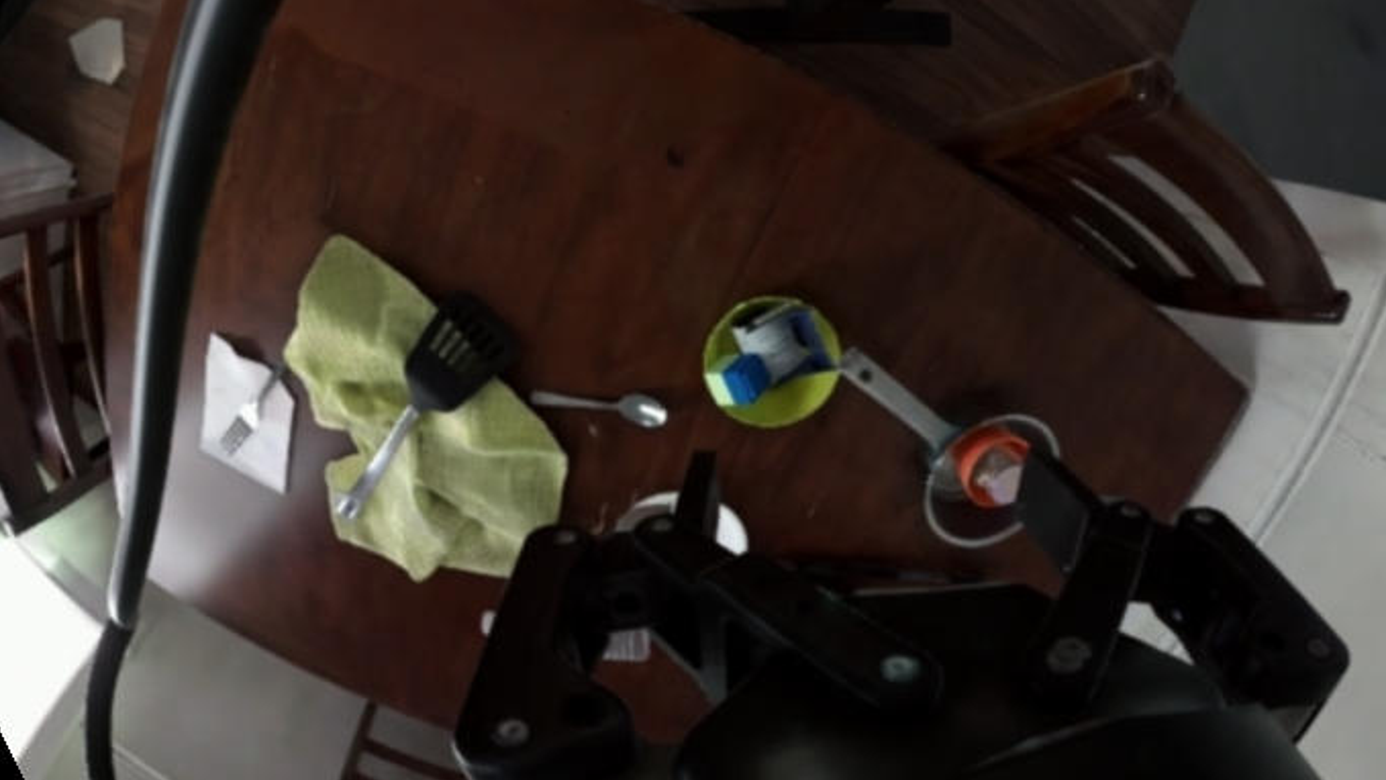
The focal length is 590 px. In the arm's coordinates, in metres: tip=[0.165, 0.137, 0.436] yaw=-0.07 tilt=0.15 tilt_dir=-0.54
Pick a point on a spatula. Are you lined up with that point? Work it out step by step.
Spatula: at (423, 380)
Going straight down, the gripper lands at: (744, 248)
Offset right in the image ≈ -0.293 m
Offset up in the image ≈ -0.096 m
Image right, in the arm's axes = (cos(yaw), sin(yaw)) = (cos(-0.07), sin(-0.07)) = (0.998, -0.070)
Image up, in the arm's axes = (-sin(yaw), cos(yaw)) = (0.070, 0.998)
Move = offset right * image right + offset up * image up = -0.293 * (0.998, -0.070) + (-0.096) * (0.070, 0.998) = (-0.299, -0.075) m
Goal = tip + move = (0.165, 0.137) + (-0.299, -0.075) = (-0.134, 0.062) m
Length of the move = sqrt((-0.299)^2 + (-0.075)^2) = 0.308 m
Lined up (within 0.02 m)? 0.308 >= 0.02, so no
